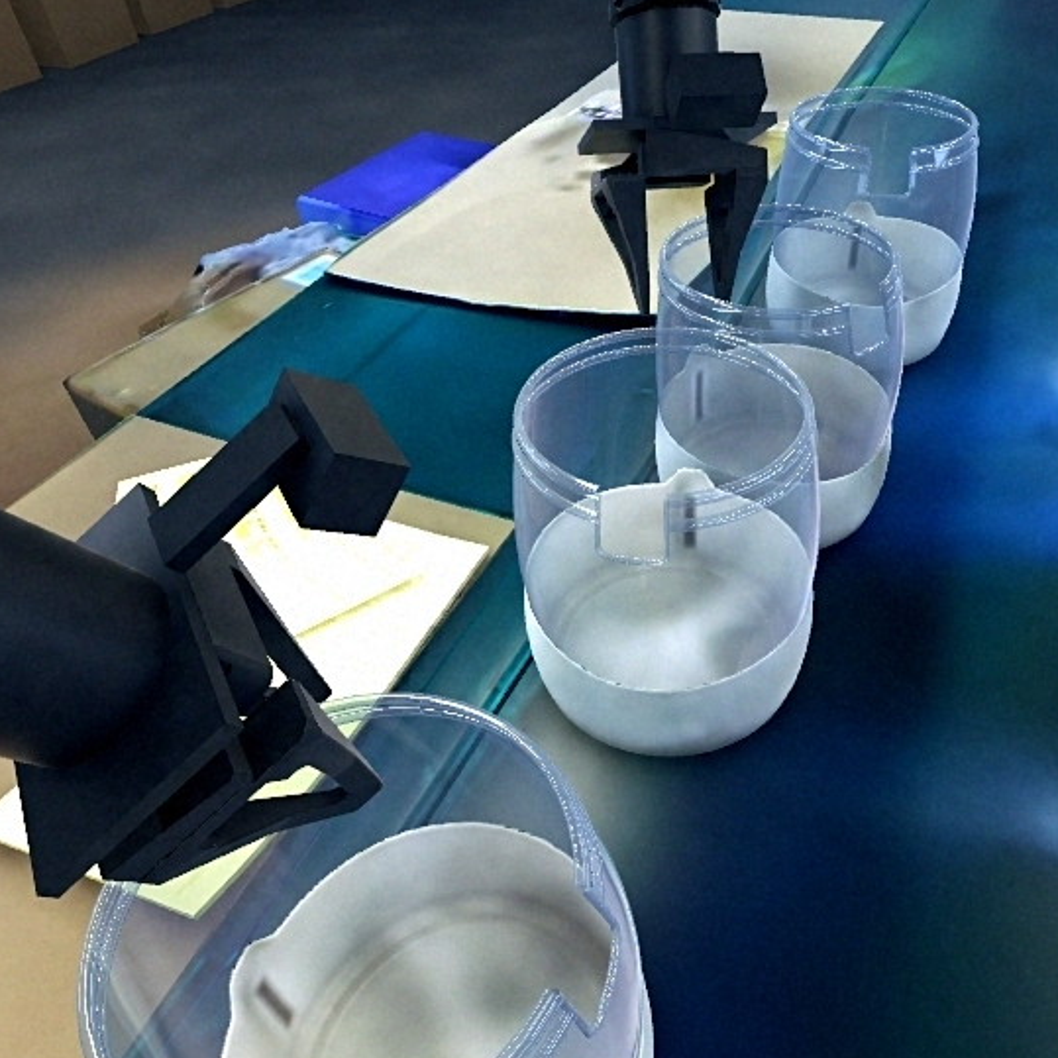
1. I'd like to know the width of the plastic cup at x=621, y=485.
149 millimetres
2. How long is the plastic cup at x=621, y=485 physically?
233 millimetres
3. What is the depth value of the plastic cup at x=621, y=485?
558 millimetres
